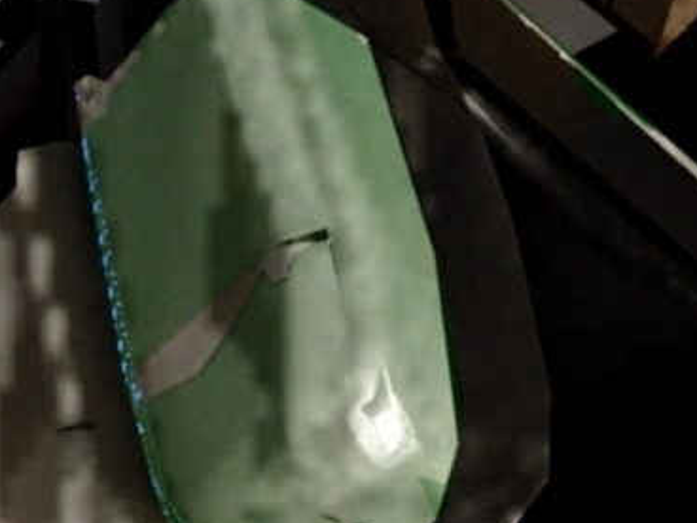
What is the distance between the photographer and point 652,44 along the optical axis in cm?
45.7

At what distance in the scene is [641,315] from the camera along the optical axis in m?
0.077

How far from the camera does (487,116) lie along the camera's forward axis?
69 mm

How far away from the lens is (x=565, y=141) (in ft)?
0.238

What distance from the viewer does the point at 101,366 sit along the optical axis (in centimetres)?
6.0

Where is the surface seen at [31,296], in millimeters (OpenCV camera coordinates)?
(-18, 2, 63)

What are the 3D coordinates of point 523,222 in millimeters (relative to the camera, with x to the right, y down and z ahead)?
(11, -3, 72)

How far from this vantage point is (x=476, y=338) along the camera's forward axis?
0.161 ft

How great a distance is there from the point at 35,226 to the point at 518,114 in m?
0.031

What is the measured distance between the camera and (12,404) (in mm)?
62

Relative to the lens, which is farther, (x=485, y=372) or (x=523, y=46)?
(x=523, y=46)

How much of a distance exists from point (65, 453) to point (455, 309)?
0.074 feet

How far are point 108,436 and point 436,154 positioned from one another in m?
0.022

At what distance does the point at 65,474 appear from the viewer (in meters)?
0.057

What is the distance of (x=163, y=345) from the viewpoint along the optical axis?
5.0 centimetres

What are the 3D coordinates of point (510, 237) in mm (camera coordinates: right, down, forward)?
(8, -1, 58)

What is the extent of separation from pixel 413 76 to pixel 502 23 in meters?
0.021
